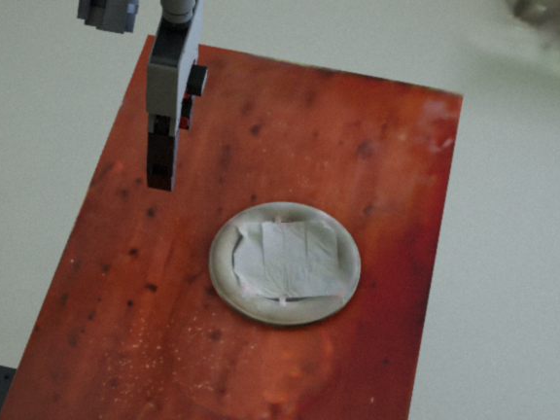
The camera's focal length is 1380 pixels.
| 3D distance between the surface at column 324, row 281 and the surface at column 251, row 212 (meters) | 0.2 |
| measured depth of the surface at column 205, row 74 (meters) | 2.0 |
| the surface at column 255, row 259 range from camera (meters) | 2.2 |
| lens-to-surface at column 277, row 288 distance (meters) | 2.1 |
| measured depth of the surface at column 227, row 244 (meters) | 2.2 |
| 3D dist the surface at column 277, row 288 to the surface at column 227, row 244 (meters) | 0.1 |
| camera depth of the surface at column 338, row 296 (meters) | 2.1 |
